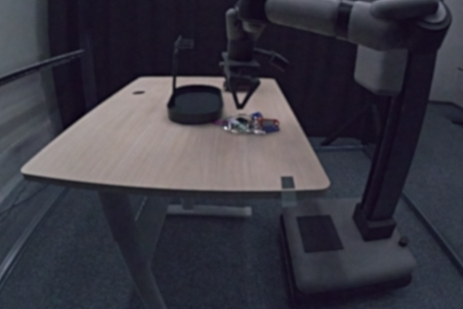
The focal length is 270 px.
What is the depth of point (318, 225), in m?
1.00
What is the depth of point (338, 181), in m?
1.68
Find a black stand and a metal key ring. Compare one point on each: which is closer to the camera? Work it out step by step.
Black stand: pixel (203, 109), depth ≈ 73.1 cm
Metal key ring: pixel (267, 129), depth ≈ 61.7 cm
Compare the depths: 61.7 < 73.1
Closer: metal key ring
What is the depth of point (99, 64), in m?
1.88
